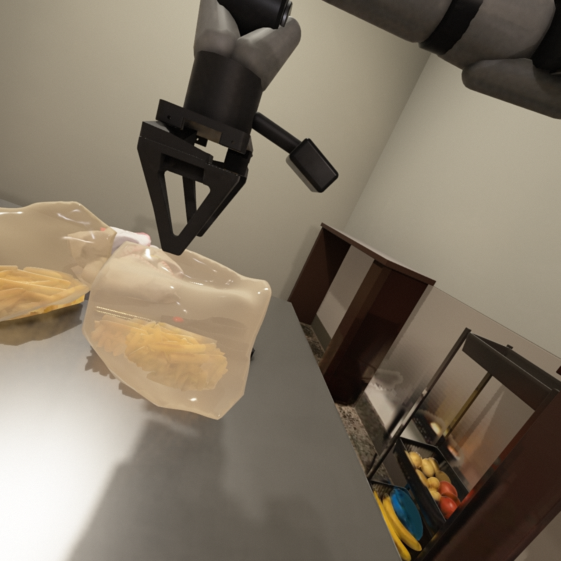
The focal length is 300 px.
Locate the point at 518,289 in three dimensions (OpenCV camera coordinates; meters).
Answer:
(1.029, 0.039, 1.302)

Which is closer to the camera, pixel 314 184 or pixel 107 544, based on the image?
pixel 107 544

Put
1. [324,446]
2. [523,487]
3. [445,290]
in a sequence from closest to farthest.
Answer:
[324,446], [523,487], [445,290]

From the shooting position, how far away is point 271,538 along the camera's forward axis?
0.216 meters

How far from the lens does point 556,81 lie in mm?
257

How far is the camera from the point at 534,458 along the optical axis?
0.767 meters

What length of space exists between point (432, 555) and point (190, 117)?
4.236ft

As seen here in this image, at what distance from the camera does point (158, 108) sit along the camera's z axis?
204mm

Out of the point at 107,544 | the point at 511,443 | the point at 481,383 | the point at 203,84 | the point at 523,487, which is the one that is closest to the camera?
the point at 107,544

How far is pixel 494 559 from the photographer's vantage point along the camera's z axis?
0.771 meters

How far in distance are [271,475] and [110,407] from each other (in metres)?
0.151

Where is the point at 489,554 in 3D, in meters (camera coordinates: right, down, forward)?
(0.545, 0.715, 0.784)

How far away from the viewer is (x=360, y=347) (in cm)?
186.6

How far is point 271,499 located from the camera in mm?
243

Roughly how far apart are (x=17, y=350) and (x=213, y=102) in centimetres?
27.5

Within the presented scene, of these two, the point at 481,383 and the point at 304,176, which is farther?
the point at 481,383

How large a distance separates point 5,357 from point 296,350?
364mm

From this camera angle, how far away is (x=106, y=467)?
0.699ft

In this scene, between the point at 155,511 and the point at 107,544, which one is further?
the point at 155,511

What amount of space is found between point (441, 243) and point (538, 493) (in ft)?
4.441

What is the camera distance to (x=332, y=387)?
1942mm

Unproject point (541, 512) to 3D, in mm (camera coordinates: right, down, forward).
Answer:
(624, 555, 720)

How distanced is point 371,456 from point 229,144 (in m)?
1.874
